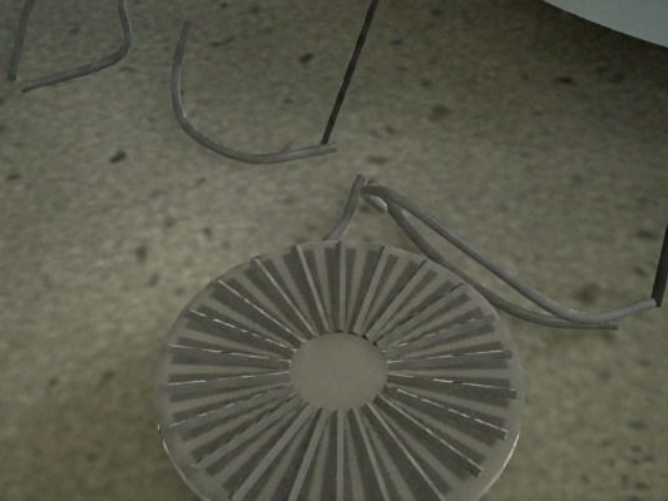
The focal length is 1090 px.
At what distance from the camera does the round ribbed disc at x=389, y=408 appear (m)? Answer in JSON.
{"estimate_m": 0.426}
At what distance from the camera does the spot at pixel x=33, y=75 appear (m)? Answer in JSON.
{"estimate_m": 0.669}
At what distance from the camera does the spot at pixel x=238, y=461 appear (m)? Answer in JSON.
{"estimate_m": 0.411}
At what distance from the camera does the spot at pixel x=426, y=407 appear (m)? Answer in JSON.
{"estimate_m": 0.427}
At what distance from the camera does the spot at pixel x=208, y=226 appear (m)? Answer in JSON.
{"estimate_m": 0.580}
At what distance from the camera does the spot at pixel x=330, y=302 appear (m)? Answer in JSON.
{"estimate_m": 0.465}
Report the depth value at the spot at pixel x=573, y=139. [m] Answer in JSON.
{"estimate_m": 0.626}
